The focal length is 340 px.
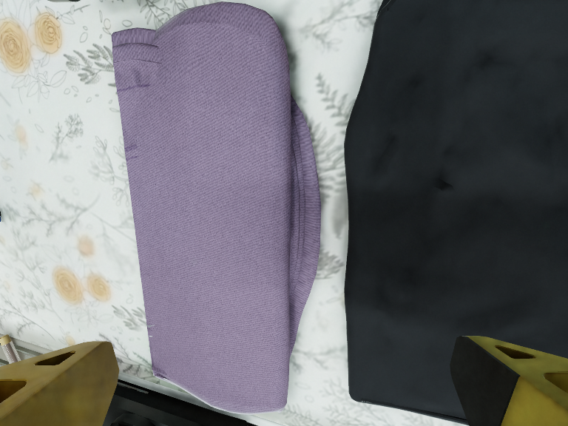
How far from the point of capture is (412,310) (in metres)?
0.18

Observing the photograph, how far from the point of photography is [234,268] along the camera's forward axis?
0.21 meters

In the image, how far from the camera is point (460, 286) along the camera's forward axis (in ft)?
0.54

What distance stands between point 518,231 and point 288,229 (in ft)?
0.37

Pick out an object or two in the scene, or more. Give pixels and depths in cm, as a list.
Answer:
- purple folded cloth (205,273): 22.5 cm

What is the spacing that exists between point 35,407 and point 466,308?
0.17m

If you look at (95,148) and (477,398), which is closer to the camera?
(477,398)

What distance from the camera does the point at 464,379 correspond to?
87 mm

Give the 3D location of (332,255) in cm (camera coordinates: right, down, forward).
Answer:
(3.0, 2.6, 20.6)

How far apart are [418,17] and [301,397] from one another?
0.803ft

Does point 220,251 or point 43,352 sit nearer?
point 220,251

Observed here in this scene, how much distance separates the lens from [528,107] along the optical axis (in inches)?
5.38

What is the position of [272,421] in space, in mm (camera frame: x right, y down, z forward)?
(-9, 164, 265)

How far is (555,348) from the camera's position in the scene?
159 millimetres

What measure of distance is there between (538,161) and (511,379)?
0.10 metres

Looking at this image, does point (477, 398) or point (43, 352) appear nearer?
point (477, 398)

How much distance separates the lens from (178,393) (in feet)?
0.98

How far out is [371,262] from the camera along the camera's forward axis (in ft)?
0.59
